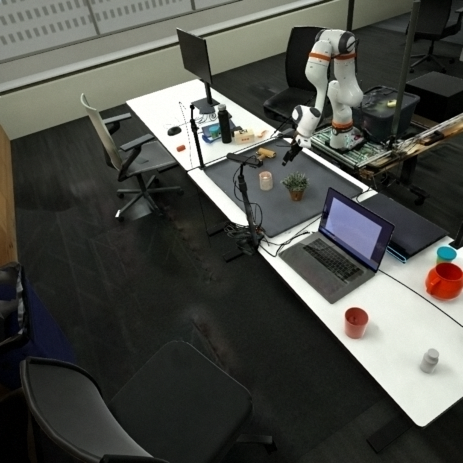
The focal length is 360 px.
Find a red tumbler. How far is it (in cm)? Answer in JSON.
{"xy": [355, 320], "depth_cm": 139.3}
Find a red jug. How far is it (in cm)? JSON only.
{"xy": [442, 282], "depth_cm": 137.5}
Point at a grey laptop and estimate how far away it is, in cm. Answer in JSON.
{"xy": [348, 253], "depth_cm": 166.1}
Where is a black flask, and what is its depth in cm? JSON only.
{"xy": [225, 124], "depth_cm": 249.9}
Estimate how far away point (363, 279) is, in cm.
154.4
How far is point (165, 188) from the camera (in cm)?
341.9
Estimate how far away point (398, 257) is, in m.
1.606
